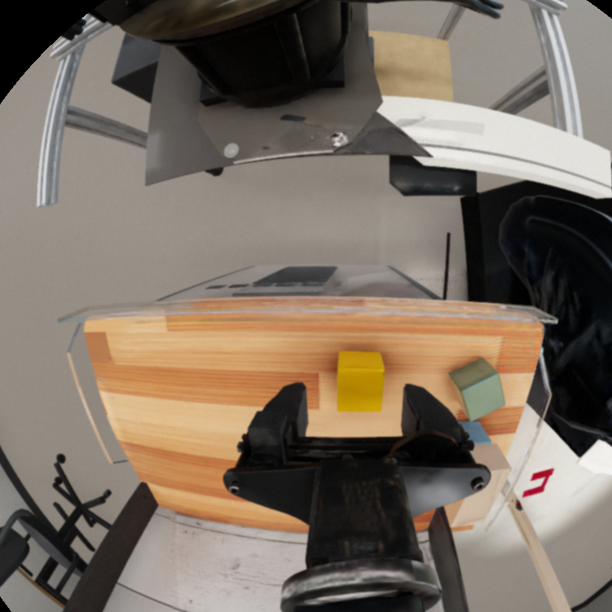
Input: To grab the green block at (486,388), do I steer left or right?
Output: right
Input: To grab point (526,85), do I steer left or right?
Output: right
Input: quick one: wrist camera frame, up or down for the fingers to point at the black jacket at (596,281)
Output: up
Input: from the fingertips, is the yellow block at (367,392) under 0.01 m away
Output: no
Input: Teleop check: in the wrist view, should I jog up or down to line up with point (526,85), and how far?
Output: 0.288 m up
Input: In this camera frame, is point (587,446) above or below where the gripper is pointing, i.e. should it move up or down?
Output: down
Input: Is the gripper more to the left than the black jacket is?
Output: yes
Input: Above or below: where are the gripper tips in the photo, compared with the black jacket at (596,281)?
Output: below
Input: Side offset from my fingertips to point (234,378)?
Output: 0.088 m left
